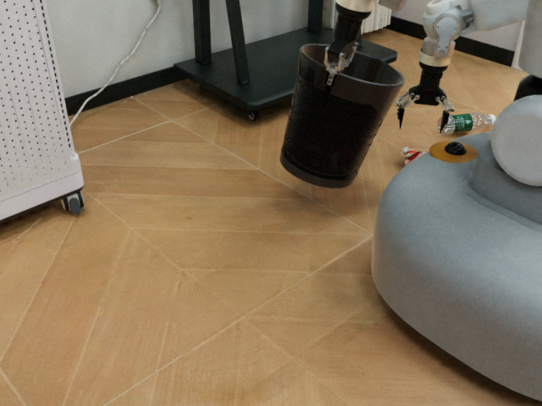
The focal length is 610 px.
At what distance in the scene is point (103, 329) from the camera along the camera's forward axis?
3.788 ft

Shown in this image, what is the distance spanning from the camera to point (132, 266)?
130.9 centimetres

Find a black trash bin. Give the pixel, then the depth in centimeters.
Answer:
[315,144], 131.6 centimeters

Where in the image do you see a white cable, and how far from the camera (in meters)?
[134, 49], 1.949 meters

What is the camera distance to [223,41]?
2225mm

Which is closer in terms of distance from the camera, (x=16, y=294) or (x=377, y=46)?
(x=16, y=294)

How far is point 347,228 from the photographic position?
4.705 ft

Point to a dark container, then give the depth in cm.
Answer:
(357,87), 122.4 cm

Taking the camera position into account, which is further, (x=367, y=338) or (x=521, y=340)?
(x=367, y=338)

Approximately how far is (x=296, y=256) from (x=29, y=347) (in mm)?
570

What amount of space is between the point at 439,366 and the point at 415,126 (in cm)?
96.8

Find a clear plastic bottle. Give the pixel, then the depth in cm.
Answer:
(458, 123), 181.1 cm

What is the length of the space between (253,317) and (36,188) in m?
0.586

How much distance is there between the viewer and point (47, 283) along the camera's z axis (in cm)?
125.8

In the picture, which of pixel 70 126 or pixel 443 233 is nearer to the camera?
pixel 443 233

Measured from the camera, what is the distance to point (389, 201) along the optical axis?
110.2 centimetres

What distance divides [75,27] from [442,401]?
1.454 metres

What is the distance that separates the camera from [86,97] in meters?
1.921

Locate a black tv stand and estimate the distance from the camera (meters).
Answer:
(241, 76), 1.898 meters

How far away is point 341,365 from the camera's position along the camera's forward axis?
3.575 ft

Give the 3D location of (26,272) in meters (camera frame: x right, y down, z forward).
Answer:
(-0.519, 0.148, 1.286)

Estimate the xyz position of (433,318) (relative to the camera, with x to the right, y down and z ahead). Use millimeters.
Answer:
(274, 195, 1023)
